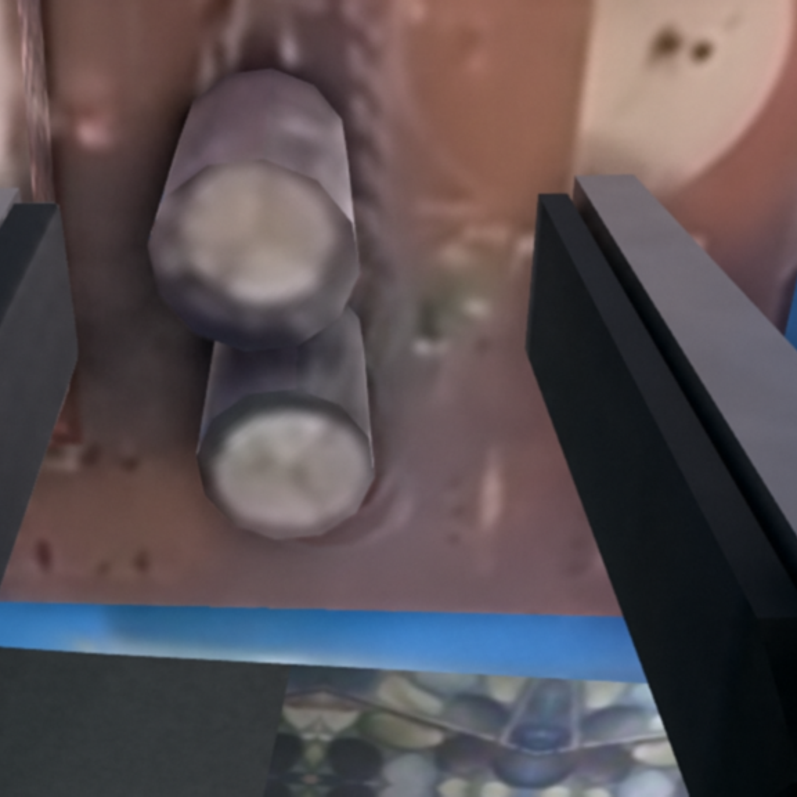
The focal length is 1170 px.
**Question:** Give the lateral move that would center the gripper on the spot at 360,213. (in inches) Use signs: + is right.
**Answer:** 0.2

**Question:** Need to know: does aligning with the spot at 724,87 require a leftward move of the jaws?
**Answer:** no

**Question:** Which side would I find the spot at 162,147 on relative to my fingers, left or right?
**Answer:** left

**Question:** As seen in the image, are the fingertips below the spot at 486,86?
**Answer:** yes

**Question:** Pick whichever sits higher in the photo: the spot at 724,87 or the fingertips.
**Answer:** the spot at 724,87

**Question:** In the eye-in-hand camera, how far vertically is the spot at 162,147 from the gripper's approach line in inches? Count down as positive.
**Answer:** -0.1

